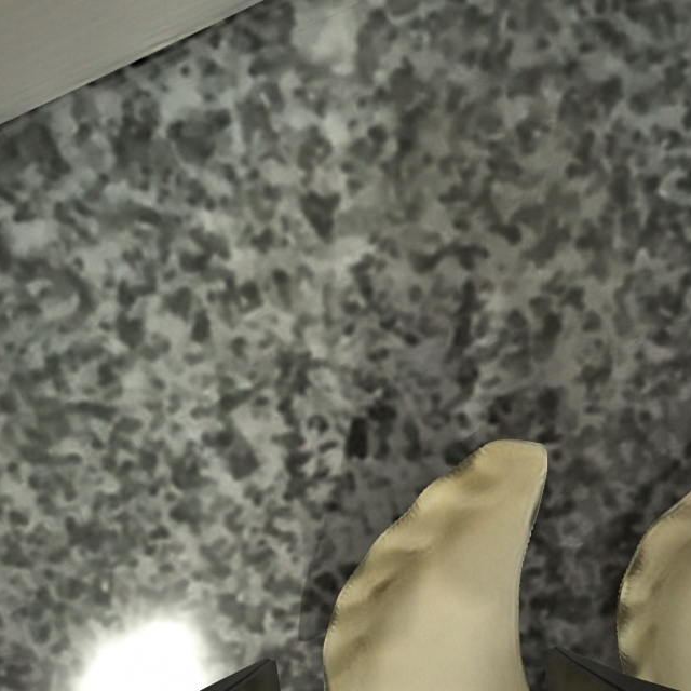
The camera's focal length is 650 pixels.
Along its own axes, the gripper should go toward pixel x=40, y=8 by 56 millimeters left and 134 millimeters up.
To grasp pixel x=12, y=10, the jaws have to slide left.
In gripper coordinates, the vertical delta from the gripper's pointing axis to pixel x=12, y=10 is 134 millimeters up.
